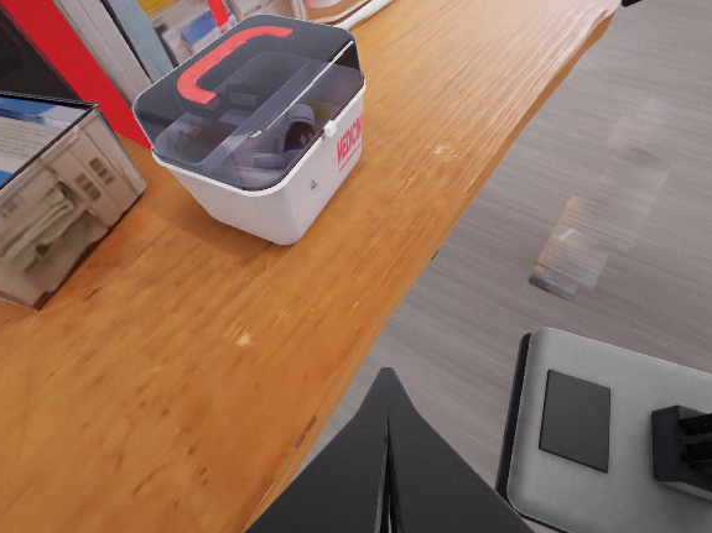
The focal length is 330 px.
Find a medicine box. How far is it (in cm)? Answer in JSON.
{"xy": [282, 105], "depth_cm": 28.5}
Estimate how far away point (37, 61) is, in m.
0.481
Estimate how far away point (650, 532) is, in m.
0.674
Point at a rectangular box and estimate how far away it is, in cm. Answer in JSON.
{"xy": [83, 203], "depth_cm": 37.8}
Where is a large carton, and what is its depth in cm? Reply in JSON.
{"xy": [15, 192], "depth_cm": 31.5}
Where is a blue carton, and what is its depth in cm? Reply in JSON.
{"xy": [13, 106], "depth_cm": 37.6}
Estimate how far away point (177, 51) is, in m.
0.449
